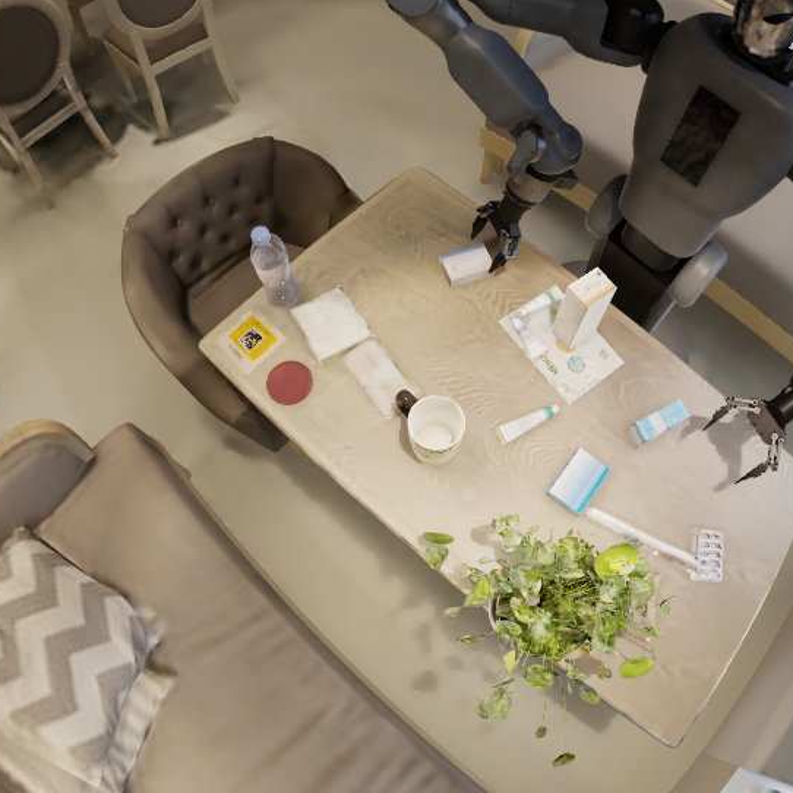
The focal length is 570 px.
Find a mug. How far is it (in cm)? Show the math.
Location: (425, 417)
Opposite edges: (408, 432), (462, 411)
Span in pixels = sqrt((462 - 408)^2 + (432 - 411)^2) = 58 px
Real span: about 9.6 cm
Depth = focal length * real span / span in pixels = 570 * 9.6 / 58 = 94.3 cm
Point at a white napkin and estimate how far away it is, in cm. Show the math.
Location: (346, 328)
Opposite edges: (305, 337), (355, 309)
Span in pixels = sqrt((355 - 305)^2 + (337 - 309)^2) = 57 px
Real span: about 11.4 cm
Depth = focal length * real span / span in pixels = 570 * 11.4 / 57 = 114.0 cm
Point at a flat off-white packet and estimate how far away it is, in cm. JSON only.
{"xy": [382, 370], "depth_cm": 105.0}
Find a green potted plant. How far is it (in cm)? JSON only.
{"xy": [556, 594], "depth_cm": 80.3}
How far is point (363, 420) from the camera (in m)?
1.018
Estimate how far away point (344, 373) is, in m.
1.052
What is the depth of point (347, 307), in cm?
110.3
